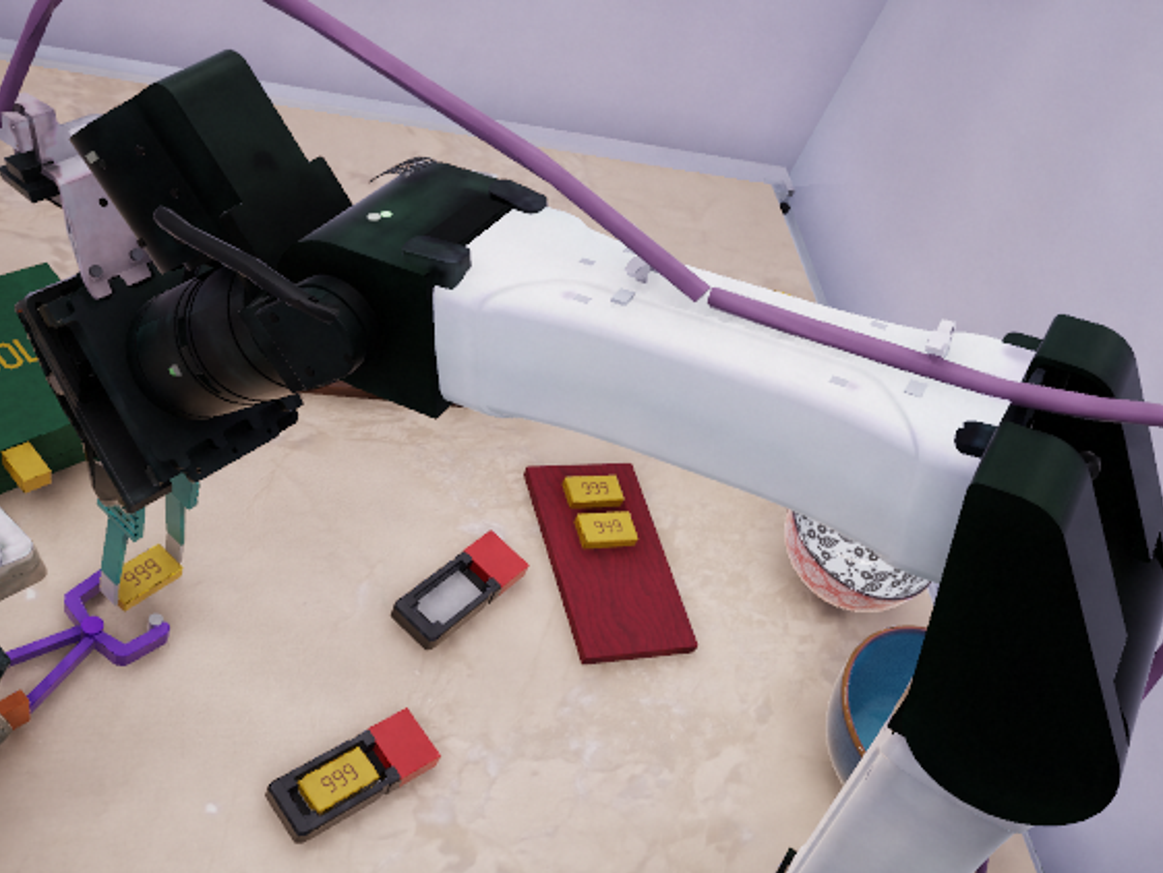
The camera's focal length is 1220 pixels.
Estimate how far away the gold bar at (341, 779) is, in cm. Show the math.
True span ~ 4.1 cm
Edge pixels: (305, 800), (369, 763)
Span in pixels = sqrt((369 - 305)**2 + (800 - 763)**2) = 74 px
Distance from the camera = focal length * true span / span in pixels = 1220 * 4.1 / 74 = 67.6 cm
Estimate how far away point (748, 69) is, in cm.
112.6
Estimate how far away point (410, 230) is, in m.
0.401
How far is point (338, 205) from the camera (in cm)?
45.6
